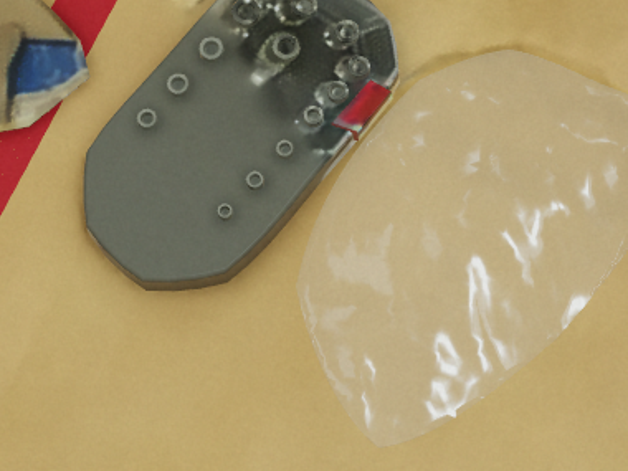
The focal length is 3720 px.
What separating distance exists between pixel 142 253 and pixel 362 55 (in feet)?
0.860

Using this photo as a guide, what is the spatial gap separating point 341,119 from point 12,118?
0.296 m

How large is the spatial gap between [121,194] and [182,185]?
0.054m

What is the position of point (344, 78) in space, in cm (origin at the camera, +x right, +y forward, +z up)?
(2.7, 327.4, 13.8)

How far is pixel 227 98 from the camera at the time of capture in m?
3.275

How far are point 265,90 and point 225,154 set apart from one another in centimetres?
6.8

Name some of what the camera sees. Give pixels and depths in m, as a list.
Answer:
- cardboard offcut [12, 48]: 3.322 m
- crumpled clear bag [476, 152]: 3.248 m
- dark grey octagonal tray [167, 177]: 3.258 m

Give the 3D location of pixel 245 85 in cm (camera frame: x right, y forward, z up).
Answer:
(-6.0, 327.7, 13.2)

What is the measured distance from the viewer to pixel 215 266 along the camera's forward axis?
323.2cm

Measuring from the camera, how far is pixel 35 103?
331.3 cm

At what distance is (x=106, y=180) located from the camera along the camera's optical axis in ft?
10.696

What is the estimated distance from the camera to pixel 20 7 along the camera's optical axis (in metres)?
3.333

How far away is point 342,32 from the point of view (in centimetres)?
328.5

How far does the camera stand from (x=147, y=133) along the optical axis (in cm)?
327.0

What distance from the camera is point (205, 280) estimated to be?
3240mm
